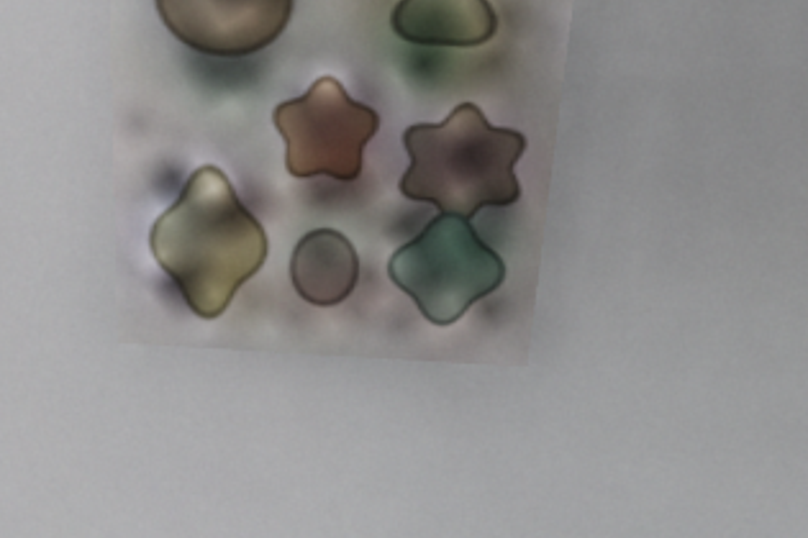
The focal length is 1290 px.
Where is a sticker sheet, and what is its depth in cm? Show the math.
Pixel: (339, 124)
Edge pixels: (112, 113), (556, 142)
Size in pixels = √((556 − 112)² + (142 − 113)²) = 445 px
Actual size ≈ 7.2 cm
Depth = focal length × actual size ÷ size in pixels = 1290 × 7.2 ÷ 445 = 20.9 cm
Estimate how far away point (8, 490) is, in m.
0.24
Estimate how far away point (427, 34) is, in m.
0.20
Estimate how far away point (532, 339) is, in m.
0.23
